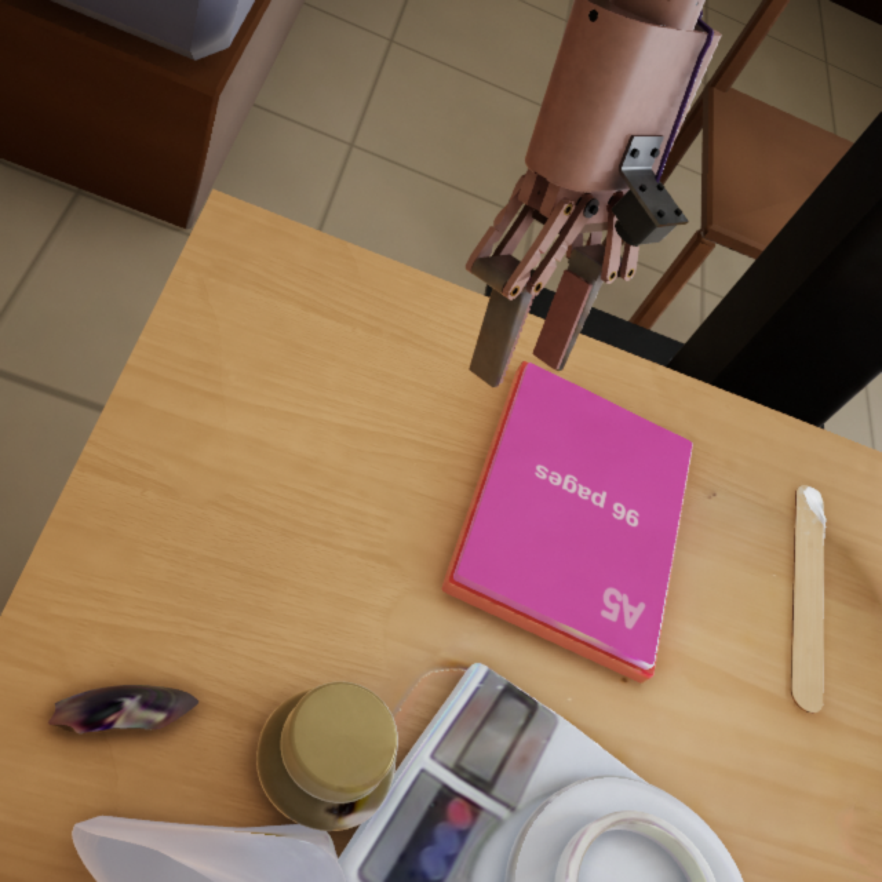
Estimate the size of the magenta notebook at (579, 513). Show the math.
Actual span ~ 14.7 cm
Endpoints: (485, 481), (675, 546)
Span in the image = sqrt((675 - 485)**2 + (546 - 481)**2) = 201 px
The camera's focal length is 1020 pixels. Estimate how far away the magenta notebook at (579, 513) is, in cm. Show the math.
Depth = focal length * actual span / span in the image = 1020 * 14.7 / 201 = 74.6 cm
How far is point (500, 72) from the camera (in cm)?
237.0
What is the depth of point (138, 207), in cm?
173.5
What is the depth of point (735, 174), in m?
1.60
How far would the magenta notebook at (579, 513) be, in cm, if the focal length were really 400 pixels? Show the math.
Depth = focal length * actual span / span in the image = 400 * 14.7 / 201 = 29.3 cm
